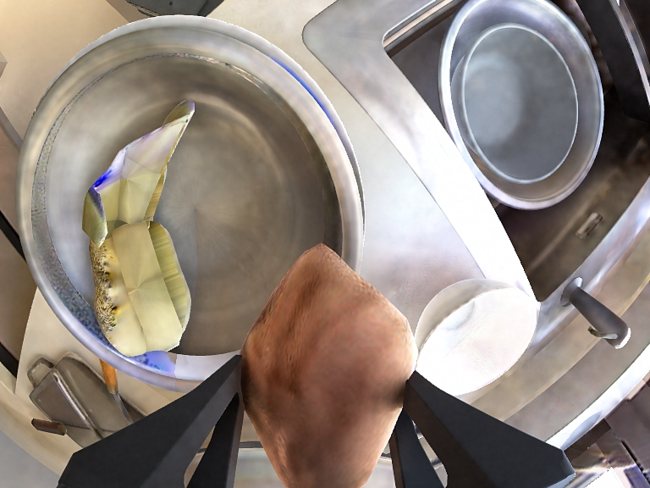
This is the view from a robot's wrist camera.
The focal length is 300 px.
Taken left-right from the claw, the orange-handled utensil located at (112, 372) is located 10.2 inches left.
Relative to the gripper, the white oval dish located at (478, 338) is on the right.
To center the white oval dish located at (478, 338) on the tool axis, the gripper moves 7.3 inches right and 5.0 inches down.
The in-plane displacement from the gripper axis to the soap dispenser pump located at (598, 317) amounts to 13.9 inches right and 3.8 inches down.
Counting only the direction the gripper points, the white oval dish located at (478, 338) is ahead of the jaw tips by 6.0 inches.
